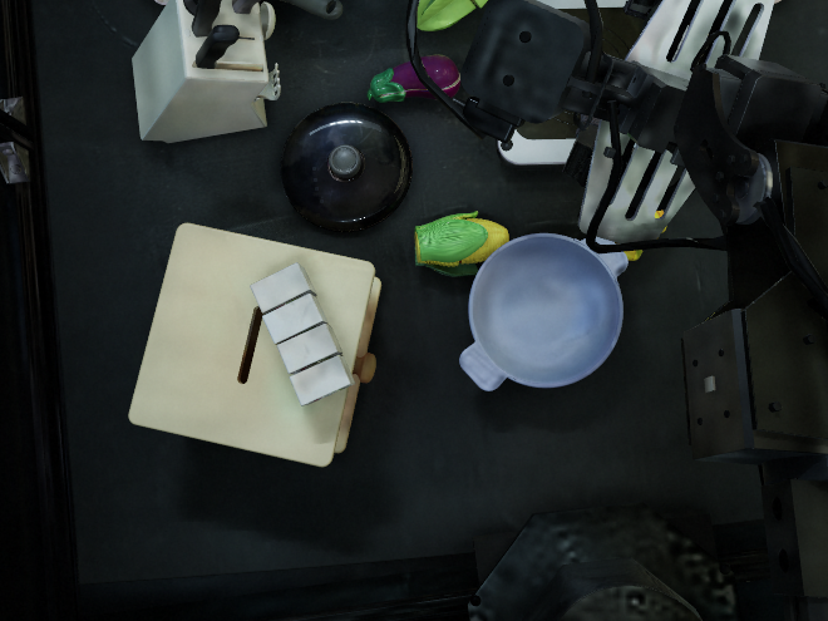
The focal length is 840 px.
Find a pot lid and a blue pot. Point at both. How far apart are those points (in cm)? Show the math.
Pot lid: at (348, 177), depth ≈ 71.5 cm
Blue pot: at (555, 320), depth ≈ 70.5 cm
Offset across the image ≈ 21.2 cm
Depth offset = 71.5 - 70.5 = 1.0 cm
Total distance = sqrt(offset across the image^2 + depth offset^2) = sqrt(21.2^2 + 1.0^2) = 21.2 cm
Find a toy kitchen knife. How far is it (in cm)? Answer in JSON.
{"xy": [205, 9], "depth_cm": 58.7}
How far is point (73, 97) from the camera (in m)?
0.754
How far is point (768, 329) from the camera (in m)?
0.268
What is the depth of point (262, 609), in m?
0.688
